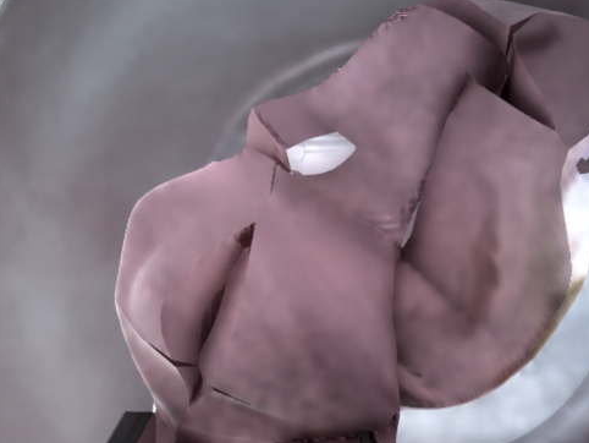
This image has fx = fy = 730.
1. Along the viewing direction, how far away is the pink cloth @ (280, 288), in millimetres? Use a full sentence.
From the lens, the pink cloth @ (280, 288) is about 149 millimetres away.
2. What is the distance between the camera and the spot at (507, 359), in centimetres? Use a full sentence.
The range from the camera to the spot at (507, 359) is 16.2 centimetres.
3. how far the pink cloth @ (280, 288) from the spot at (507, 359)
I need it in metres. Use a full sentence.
Going straight from the pink cloth @ (280, 288) to the spot at (507, 359) covers 0.054 metres.
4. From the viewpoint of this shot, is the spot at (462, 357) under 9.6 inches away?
yes
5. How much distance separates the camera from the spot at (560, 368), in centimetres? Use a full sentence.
The spot at (560, 368) is at a depth of 21.8 centimetres.
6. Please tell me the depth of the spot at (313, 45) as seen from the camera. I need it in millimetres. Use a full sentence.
Along the camera's viewing axis, the spot at (313, 45) is 217 millimetres out.
